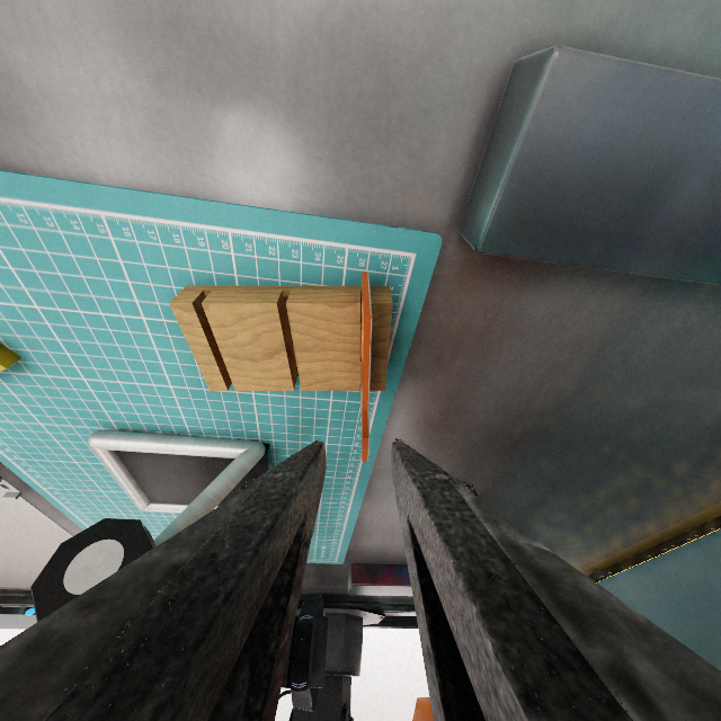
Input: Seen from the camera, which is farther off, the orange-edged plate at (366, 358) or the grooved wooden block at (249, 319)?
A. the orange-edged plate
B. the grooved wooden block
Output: B
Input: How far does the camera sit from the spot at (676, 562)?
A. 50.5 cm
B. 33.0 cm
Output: B
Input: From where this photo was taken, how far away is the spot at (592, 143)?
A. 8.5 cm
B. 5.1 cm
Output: A
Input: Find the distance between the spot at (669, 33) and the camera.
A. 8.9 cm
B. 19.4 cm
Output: A
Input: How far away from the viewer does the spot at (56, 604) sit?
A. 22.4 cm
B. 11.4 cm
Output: B
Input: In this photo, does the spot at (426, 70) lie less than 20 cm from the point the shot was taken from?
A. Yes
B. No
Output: A
